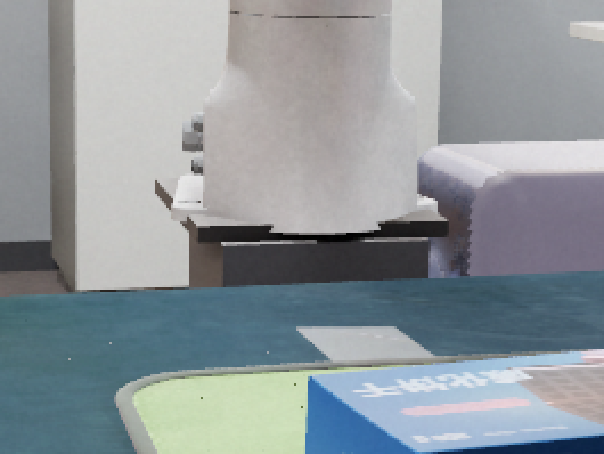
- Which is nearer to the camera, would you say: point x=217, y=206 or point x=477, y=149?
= point x=217, y=206
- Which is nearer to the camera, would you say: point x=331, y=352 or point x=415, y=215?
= point x=331, y=352
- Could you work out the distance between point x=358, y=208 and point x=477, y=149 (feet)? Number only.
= 0.8
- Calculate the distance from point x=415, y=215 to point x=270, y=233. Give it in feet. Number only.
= 0.4
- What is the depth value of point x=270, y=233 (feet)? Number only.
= 4.0
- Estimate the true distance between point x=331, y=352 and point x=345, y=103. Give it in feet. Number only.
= 1.1
